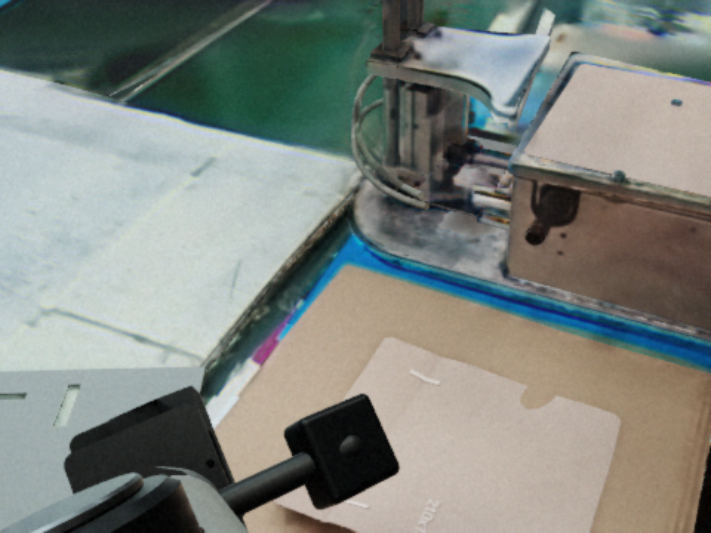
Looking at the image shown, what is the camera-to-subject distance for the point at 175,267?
774 mm

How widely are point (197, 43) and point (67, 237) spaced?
514 mm

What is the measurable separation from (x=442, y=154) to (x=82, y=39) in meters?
0.725

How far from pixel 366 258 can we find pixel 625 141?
27.0cm

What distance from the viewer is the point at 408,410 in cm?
62.8

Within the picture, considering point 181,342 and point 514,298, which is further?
point 514,298

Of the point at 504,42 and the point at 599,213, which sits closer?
the point at 599,213

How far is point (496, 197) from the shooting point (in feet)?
2.452

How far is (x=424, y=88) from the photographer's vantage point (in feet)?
2.493

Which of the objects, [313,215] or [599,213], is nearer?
[599,213]

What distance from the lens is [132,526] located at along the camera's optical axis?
0.622 feet

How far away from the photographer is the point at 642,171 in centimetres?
64.0

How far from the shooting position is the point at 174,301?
0.735 meters

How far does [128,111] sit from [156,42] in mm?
256

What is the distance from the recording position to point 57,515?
0.198m

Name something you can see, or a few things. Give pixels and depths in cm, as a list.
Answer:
- press machine (568, 258): 69.2 cm

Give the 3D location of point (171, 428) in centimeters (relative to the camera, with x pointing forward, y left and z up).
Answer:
(37.3, 8.7, -7.6)

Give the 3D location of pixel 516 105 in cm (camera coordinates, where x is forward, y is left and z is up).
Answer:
(67.6, -13.8, 13.8)
